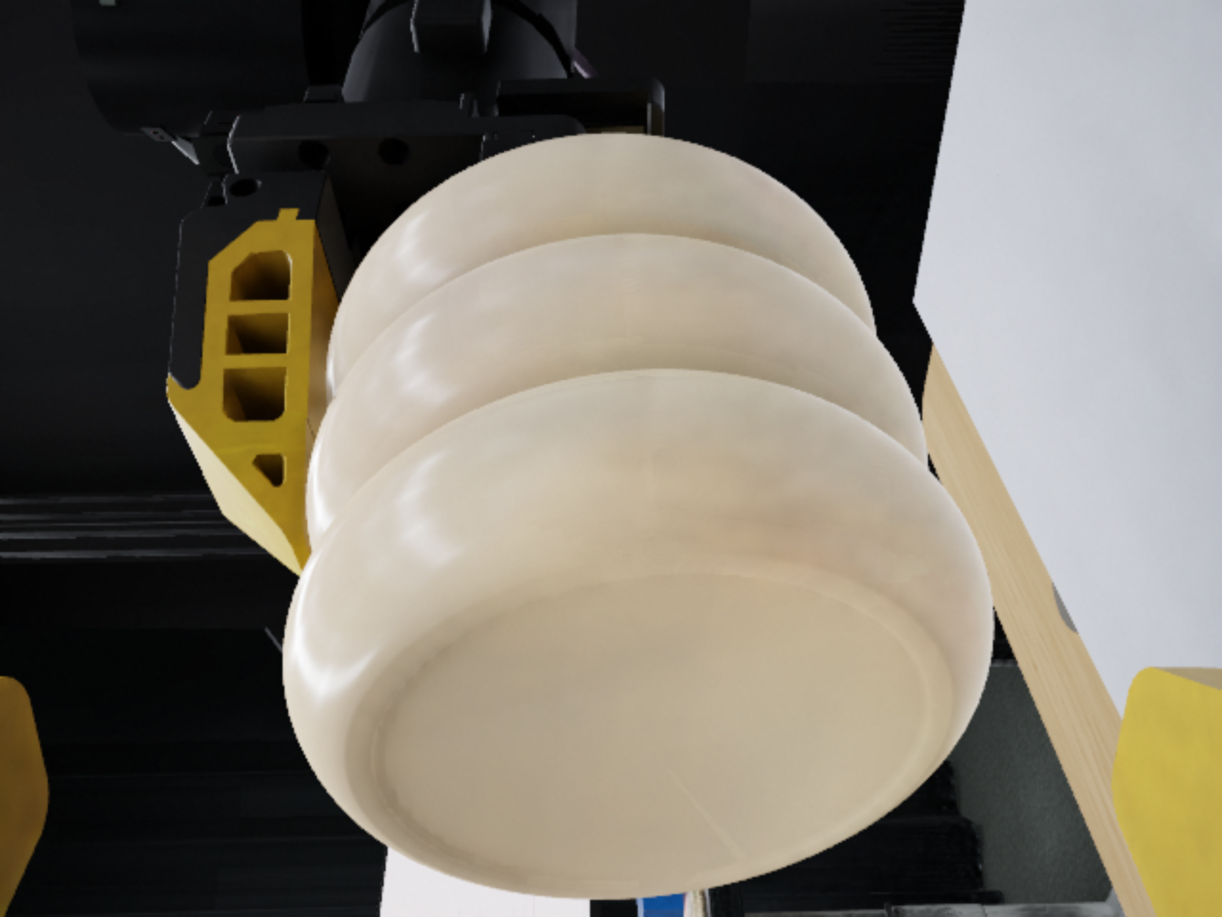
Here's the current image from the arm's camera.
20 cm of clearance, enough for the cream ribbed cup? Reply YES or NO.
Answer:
YES
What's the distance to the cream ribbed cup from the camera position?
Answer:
13.1 cm
